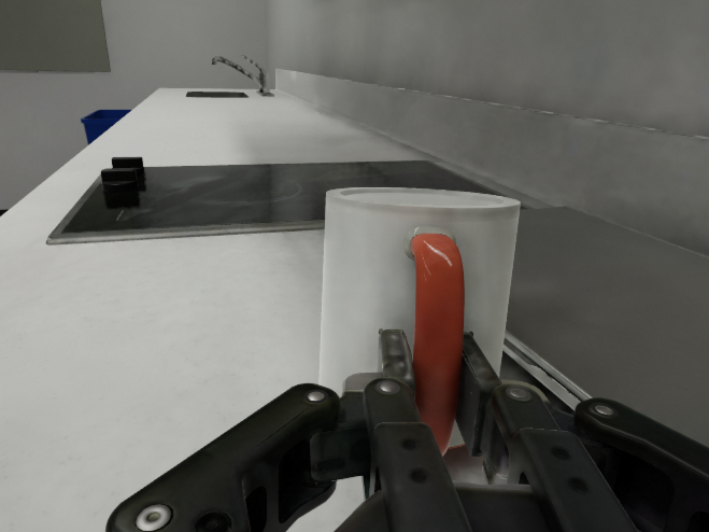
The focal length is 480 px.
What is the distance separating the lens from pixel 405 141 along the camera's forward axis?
102.1 centimetres

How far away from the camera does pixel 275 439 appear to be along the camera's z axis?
0.330 feet

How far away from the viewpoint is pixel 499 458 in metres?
0.125

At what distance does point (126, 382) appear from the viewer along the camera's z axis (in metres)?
0.244

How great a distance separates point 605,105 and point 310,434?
0.557 meters

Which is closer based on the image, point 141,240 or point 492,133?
point 141,240

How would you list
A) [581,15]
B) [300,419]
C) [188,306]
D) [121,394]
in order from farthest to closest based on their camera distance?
[581,15] → [188,306] → [121,394] → [300,419]

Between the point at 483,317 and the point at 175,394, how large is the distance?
154mm

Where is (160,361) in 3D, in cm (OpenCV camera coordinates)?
(-10.7, 5.3, 26.3)

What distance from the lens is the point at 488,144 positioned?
73.1cm

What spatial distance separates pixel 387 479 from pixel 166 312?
0.263m

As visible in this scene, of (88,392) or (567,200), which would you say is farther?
(567,200)

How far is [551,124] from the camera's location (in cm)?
60.1

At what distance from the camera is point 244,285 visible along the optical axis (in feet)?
1.166

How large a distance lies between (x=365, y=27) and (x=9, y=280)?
3.715 feet

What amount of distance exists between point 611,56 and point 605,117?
0.063 metres

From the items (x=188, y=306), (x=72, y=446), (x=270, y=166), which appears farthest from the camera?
(x=270, y=166)

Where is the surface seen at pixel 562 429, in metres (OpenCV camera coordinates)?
(0.050, 0.040, 0.120)

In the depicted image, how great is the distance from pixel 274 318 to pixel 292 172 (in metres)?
0.407

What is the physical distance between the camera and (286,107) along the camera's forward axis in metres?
1.694

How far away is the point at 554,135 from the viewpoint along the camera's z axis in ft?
1.958

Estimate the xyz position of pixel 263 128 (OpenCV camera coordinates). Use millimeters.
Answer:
(-221, -331, 1156)

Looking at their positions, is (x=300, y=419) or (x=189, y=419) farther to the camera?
(x=189, y=419)
